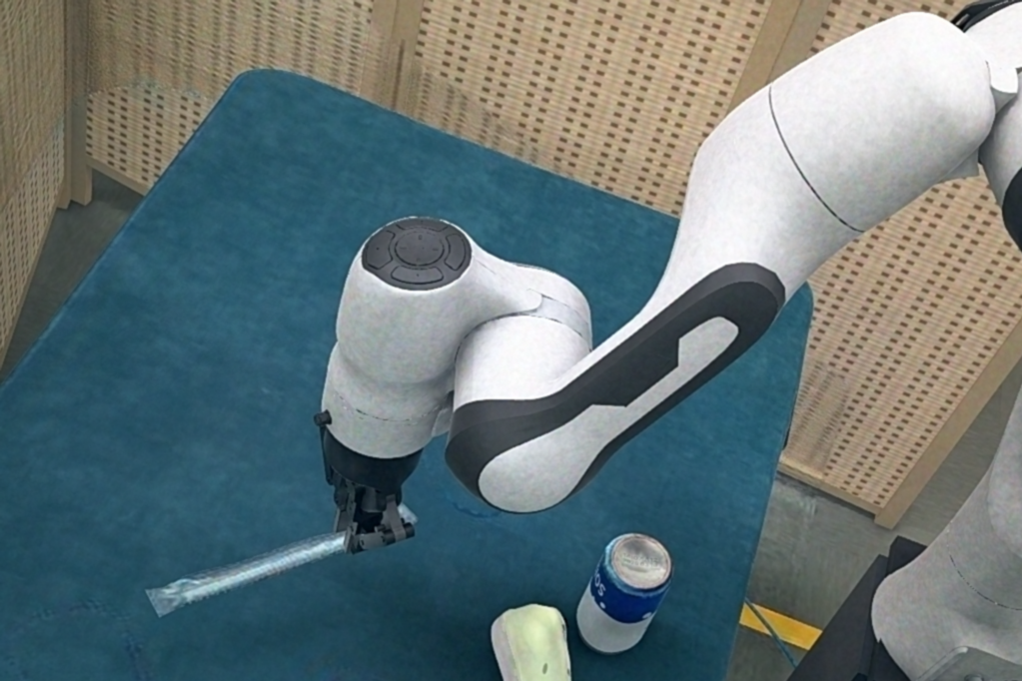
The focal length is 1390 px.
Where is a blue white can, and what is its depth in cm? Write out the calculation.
Position in the image: (625, 609)
Opposite edges: (591, 578), (656, 611)
Size in the image = √((656 - 591)² + (611 - 578)²) = 73 px
True size ≈ 6.3 cm
Depth = focal length × true size / size in the image = 1390 × 6.3 / 73 = 120.0 cm
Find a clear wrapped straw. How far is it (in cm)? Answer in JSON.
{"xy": [195, 585], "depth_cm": 108.7}
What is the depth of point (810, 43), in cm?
176.8
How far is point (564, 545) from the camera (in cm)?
130.8
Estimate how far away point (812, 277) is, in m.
2.043
